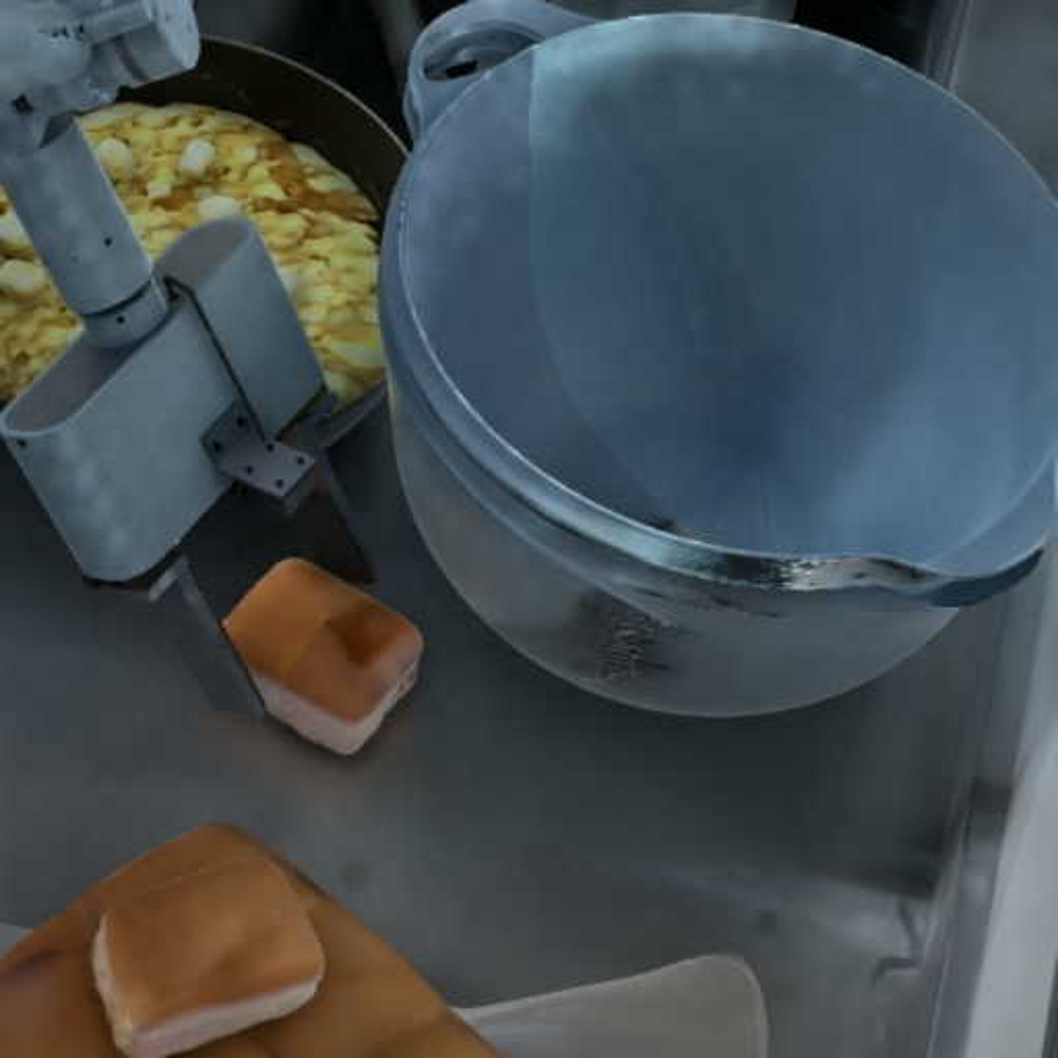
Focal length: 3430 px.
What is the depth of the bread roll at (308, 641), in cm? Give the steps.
Physical size ≈ 8.5 cm
Edge pixels: (249, 593), (390, 708)
Size in the image = √((390 - 249)² + (708 - 593)²) = 182 px
Distance from the camera = focal length · physical size / size in the image = 3430 · 8.5 / 182 = 160.2 cm
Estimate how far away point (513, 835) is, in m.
1.591
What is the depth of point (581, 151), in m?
1.659
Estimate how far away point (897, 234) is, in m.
1.673
